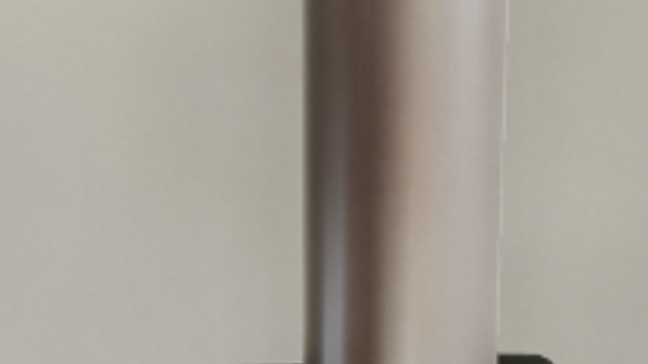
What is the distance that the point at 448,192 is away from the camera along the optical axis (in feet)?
0.242

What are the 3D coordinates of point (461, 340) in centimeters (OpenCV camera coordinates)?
(0.8, 0.9, 7.7)

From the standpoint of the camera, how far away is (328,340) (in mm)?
78

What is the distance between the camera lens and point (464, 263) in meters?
0.076

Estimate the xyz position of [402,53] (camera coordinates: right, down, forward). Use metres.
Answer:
(0.004, -0.007, 0.071)

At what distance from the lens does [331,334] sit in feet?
0.254

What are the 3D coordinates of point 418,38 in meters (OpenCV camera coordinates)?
(0.005, -0.008, 0.071)

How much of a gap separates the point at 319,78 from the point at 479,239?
13mm

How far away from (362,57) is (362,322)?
1.6 centimetres

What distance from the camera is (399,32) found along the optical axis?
2.79 inches

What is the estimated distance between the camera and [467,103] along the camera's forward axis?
0.073 meters

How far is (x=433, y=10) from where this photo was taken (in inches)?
2.78

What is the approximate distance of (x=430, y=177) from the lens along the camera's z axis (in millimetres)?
73

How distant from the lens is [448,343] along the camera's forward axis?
3.01 inches
